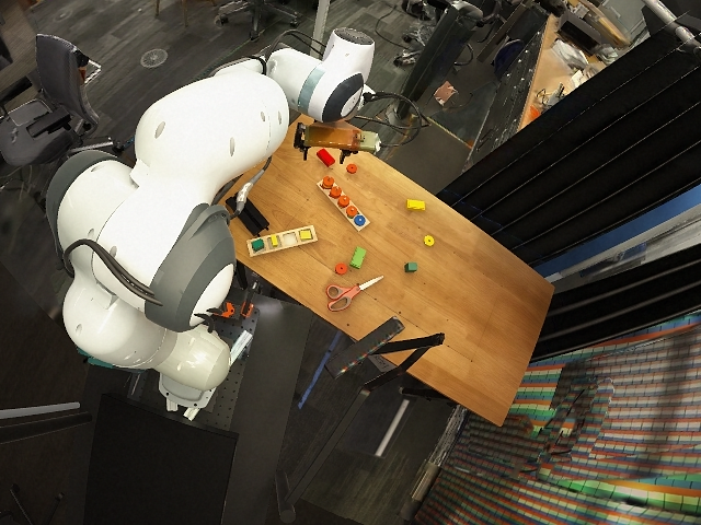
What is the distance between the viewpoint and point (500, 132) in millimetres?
1854

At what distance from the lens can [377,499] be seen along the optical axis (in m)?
1.707

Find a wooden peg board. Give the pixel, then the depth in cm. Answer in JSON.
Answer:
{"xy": [351, 203], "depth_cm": 118.8}

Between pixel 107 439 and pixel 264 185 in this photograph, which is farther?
pixel 264 185

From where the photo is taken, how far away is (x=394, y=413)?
1873mm

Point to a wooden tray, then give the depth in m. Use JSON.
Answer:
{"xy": [294, 235], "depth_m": 1.119}

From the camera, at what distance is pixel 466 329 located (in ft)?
3.820

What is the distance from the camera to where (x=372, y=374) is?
191.2cm

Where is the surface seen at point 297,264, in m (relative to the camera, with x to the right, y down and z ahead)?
(-0.162, 0.005, 1.101)

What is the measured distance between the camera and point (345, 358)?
0.644 meters

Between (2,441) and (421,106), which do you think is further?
(421,106)

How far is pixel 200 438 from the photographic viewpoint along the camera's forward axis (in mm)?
778

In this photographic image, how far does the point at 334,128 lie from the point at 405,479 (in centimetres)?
187.9

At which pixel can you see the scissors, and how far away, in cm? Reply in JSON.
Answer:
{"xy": [347, 291], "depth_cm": 110.1}

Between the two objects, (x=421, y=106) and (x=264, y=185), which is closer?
(x=264, y=185)

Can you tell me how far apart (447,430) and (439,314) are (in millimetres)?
1077

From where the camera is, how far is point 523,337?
3.962ft

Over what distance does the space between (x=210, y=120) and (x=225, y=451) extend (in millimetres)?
802

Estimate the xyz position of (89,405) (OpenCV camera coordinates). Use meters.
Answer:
(-0.740, 0.405, 0.791)

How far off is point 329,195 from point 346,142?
1.746 feet
